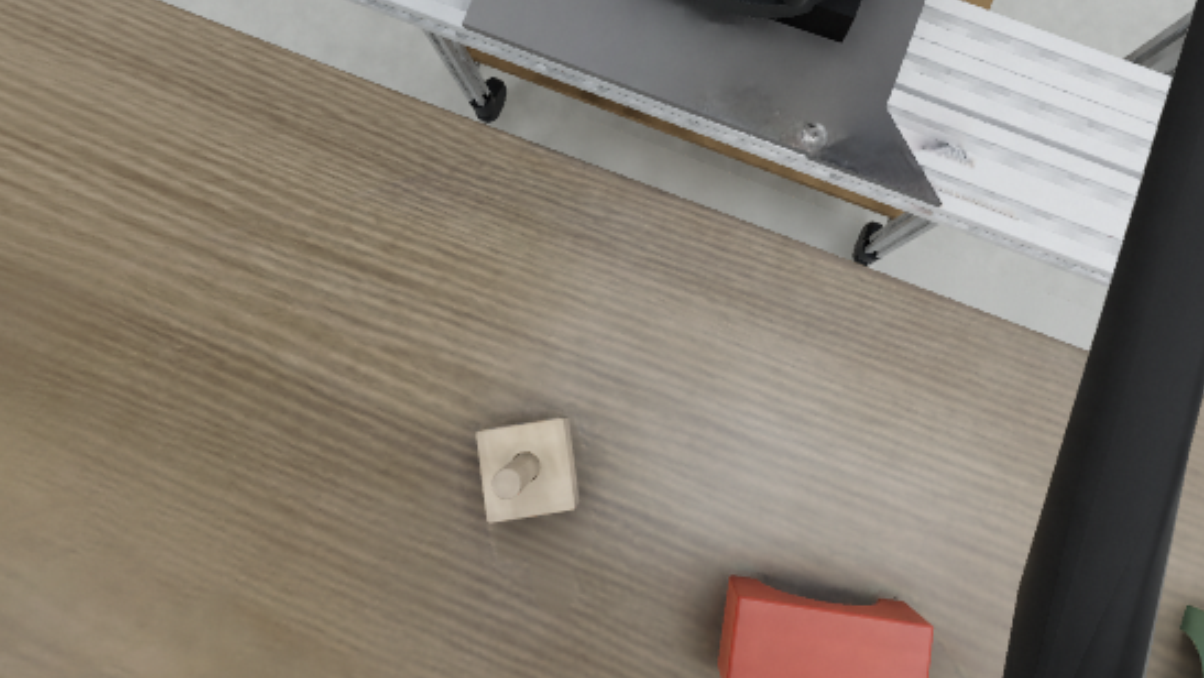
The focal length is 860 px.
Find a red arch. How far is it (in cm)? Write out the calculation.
Location: (881, 643)
Edge pixels: (722, 635), (928, 667)
Apparent size = √((928 − 722)² + (667 − 635)²) = 208 px
Physical size ≈ 6.3 cm
Distance = focal length × physical size / apparent size = 860 × 6.3 / 208 = 26.0 cm
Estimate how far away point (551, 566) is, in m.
0.297
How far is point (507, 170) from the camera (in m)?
0.314
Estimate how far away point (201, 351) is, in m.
0.306
